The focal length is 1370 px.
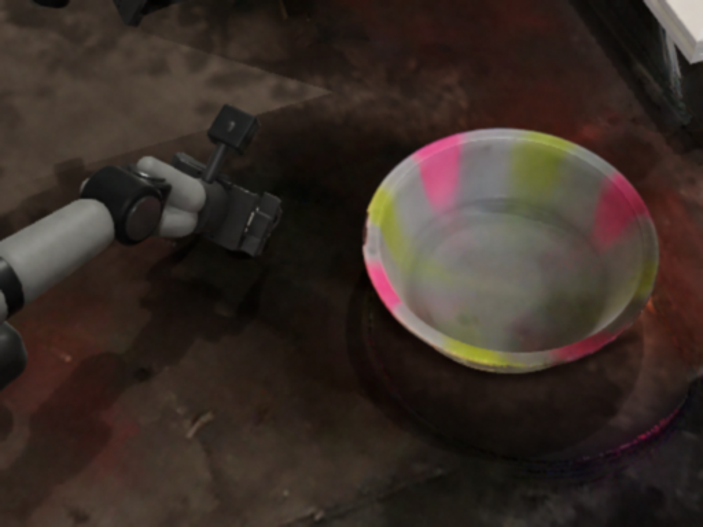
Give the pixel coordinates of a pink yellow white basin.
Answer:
(504, 277)

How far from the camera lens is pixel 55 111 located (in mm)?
1725

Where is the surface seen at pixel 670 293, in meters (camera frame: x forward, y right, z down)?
(1.559, 0.362, 0.033)

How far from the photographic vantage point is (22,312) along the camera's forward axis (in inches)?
60.92

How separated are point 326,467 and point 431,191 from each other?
0.35 m

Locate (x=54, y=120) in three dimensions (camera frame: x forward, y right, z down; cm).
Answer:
(171.7, -37.2, -17.9)

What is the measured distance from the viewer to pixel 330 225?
5.306 ft

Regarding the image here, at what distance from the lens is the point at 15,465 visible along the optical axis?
1.43m

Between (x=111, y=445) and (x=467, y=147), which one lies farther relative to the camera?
(x=467, y=147)

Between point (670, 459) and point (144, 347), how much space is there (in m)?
0.58

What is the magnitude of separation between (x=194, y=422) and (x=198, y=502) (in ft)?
0.31

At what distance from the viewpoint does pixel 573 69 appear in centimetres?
176.4

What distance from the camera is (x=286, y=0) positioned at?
1.84m

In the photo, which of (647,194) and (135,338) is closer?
(135,338)

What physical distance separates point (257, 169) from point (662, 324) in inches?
20.24

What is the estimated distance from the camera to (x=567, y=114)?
1718 mm

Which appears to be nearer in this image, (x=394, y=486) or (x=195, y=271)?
(x=394, y=486)

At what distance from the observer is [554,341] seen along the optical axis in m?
1.51
